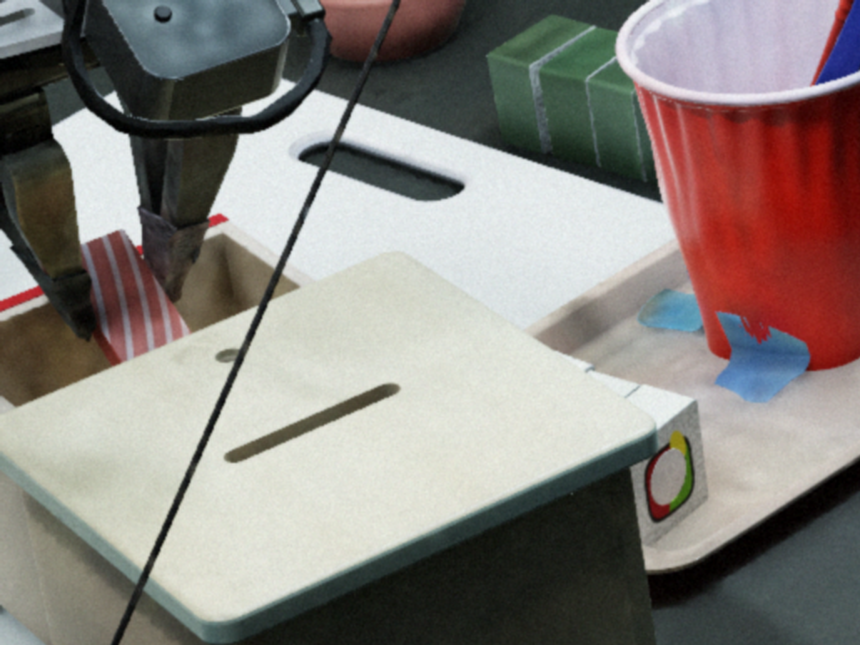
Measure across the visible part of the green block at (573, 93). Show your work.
True size: about 4.6 cm
Edges: (563, 160), (582, 37)
Apparent size = sqrt((582 - 563)^2 + (160 - 37)^2) = 124 px
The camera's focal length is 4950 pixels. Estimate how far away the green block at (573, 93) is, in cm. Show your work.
Depth = focal length * true size / apparent size = 4950 * 4.6 / 124 = 183.6 cm
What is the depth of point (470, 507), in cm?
139.7
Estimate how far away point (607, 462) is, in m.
1.42
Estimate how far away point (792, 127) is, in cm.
159.1
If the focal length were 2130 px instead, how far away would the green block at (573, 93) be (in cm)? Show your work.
Depth = focal length * true size / apparent size = 2130 * 4.6 / 124 = 79.0 cm
